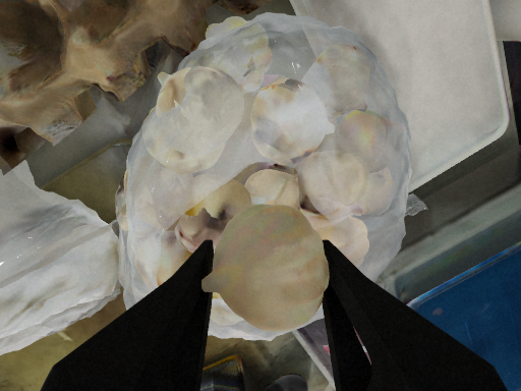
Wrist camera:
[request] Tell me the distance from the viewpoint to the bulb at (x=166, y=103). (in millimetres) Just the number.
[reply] 158
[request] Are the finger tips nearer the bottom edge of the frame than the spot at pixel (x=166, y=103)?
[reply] yes
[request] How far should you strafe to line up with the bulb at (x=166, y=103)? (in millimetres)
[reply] 46 to the left
